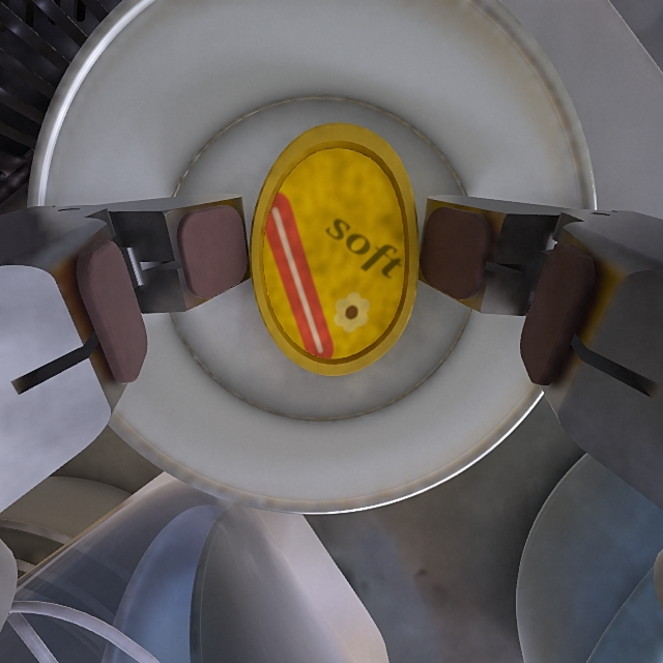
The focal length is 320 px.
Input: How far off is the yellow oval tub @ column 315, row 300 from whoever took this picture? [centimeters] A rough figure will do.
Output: 14 cm
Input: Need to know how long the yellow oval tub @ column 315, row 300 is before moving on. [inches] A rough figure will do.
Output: 4 in
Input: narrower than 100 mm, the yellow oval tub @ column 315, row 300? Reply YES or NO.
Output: YES
